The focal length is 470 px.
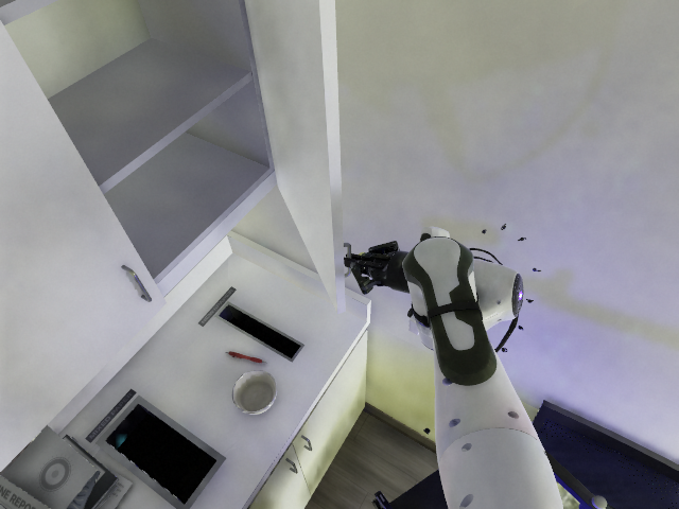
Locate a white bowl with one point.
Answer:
(254, 396)

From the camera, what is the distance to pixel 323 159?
2.323ft

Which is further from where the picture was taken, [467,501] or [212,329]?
[212,329]

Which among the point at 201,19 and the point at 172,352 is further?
the point at 172,352

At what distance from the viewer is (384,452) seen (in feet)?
6.917

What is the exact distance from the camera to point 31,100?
0.625 metres

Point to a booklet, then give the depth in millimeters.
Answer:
(84, 498), 1174 millimeters

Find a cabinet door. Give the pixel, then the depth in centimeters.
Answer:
(305, 77), 65.8 centimeters

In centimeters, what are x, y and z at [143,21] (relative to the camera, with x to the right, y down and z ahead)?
(-45.0, -53.6, 107.6)

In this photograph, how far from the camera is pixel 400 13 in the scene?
2.528 ft

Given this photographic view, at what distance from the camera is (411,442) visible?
213.1cm

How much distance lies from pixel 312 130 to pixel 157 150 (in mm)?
335

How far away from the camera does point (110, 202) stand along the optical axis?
115.3cm

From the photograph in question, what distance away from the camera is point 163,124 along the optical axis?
35.22 inches

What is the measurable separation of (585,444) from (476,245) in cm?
69.7

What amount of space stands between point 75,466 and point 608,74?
4.724 ft

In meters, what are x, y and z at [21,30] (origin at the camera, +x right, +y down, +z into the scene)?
(-0.591, -0.417, 0.870)

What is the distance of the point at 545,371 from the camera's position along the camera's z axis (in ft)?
4.064

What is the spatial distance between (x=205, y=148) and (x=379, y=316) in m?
0.740
